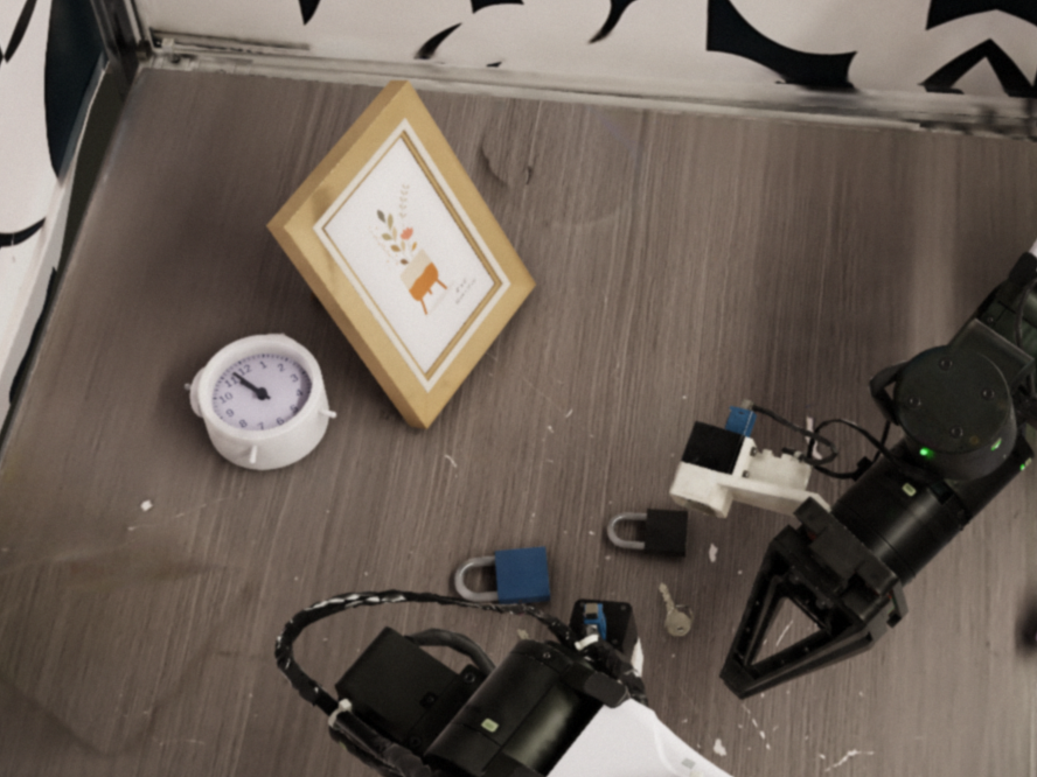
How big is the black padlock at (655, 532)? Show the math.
Real span ≈ 5.3 cm
Opposite edges: (607, 529), (686, 534)
Span in pixels = √((686 - 607)² + (534 - 529)²) = 79 px
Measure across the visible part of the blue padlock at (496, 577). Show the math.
Real span ≈ 6.2 cm
Opposite edges: (454, 581), (547, 573)
Span in pixels = √((547 - 454)² + (581 - 573)²) = 93 px
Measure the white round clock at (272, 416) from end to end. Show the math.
Real span ≈ 9.5 cm
Opposite edges: (230, 343), (298, 460)
Span in pixels = √((298 - 230)² + (460 - 343)²) = 135 px
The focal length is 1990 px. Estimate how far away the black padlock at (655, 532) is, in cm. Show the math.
Depth = focal length × real span / span in pixels = 1990 × 5.3 / 79 = 133.5 cm
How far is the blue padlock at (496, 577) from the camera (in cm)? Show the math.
Depth = focal length × real span / span in pixels = 1990 × 6.2 / 93 = 132.7 cm
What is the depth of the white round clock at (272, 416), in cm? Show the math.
Depth = focal length × real span / span in pixels = 1990 × 9.5 / 135 = 140.0 cm
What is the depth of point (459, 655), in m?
1.290
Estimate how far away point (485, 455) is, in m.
1.373
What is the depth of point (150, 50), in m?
1.611
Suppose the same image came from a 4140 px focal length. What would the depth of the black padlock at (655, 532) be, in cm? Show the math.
Depth = focal length × real span / span in pixels = 4140 × 5.3 / 79 = 277.7 cm
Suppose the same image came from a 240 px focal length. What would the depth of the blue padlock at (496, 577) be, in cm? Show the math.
Depth = focal length × real span / span in pixels = 240 × 6.2 / 93 = 16.0 cm
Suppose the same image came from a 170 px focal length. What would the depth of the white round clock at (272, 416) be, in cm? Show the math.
Depth = focal length × real span / span in pixels = 170 × 9.5 / 135 = 12.0 cm
